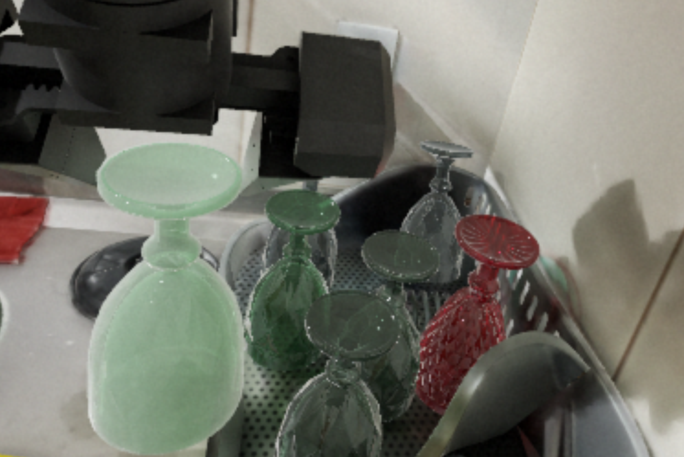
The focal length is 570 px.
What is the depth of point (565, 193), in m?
0.544
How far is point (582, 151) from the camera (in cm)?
52.3
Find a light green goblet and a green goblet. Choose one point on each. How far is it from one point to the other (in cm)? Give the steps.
Light green goblet: pixel (178, 320), depth ≈ 28.7 cm
Green goblet: pixel (270, 349), depth ≈ 51.3 cm
Difference in the image plane ≈ 9.6 cm
Depth difference = 51.3 − 28.7 = 22.6 cm
Straight-line distance = √(difference in the image plane² + depth difference²) = √(9.6² + 22.6²) = 24.6 cm
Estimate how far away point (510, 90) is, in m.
0.711
